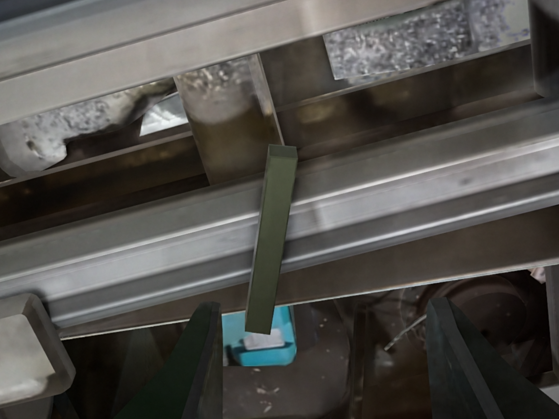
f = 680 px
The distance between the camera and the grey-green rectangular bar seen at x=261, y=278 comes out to 11.7 inches.
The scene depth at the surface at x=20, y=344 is 12.0 inches.
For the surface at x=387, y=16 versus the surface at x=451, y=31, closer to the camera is the surface at x=387, y=16.
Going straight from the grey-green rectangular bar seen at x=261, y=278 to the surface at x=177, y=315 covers 7.4 inches.
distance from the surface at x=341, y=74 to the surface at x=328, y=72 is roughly 0.7 inches
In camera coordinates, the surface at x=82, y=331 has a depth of 18.4 inches.
